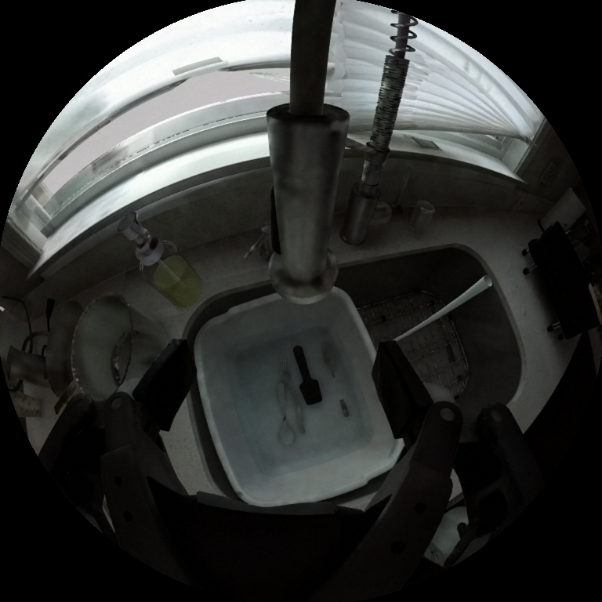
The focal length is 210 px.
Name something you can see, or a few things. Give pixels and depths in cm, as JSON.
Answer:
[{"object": "soap dispenser bottle", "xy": [175, 269], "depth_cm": 24.8}, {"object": "metal sink grid", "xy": [456, 397], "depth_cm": 45.1}, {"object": "black dish rack", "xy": [536, 259], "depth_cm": 31.3}, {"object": "soap dispenser pump", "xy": [149, 245], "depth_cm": 21.0}, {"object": "tap spout", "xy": [317, 143], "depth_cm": 5.5}, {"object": "kitchen faucet", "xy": [368, 203], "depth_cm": 29.1}]

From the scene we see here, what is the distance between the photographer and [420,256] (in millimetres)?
427

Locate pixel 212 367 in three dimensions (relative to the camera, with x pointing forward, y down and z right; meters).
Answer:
(0.367, 0.127, -0.171)

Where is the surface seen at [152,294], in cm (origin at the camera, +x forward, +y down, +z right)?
(35.1, -1.3, -29.8)

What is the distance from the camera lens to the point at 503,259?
1.287 feet

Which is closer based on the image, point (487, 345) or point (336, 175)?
point (336, 175)

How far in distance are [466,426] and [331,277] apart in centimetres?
12.5

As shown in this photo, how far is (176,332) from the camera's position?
0.320m

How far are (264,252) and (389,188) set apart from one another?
0.990 feet

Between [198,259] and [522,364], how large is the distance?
783 mm

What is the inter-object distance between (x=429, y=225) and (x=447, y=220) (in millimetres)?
81

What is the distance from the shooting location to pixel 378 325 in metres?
0.572

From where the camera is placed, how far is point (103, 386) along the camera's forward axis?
225 millimetres

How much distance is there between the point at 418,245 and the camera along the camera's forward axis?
0.394 metres

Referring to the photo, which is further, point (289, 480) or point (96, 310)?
point (289, 480)

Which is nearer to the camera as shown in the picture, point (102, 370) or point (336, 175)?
point (336, 175)

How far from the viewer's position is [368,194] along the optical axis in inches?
11.21

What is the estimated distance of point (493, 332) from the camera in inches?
15.64
